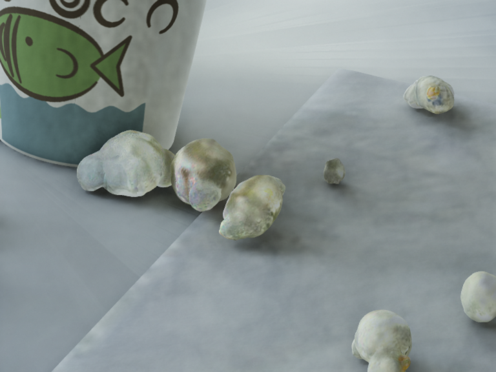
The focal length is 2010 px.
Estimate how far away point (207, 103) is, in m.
0.676
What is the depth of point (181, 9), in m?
0.603
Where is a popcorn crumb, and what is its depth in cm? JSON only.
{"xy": [332, 170], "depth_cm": 62.2}
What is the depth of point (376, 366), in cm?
51.3
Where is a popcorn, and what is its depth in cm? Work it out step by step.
Pixel: (209, 169)
Edges: (181, 200), (224, 148)
Size in pixels = √((224 - 181)² + (200 - 148)²) = 67 px
Physical size ≈ 2.0 cm
Distance = focal length · physical size / size in pixels = 2010 · 2.0 / 67 = 60.0 cm
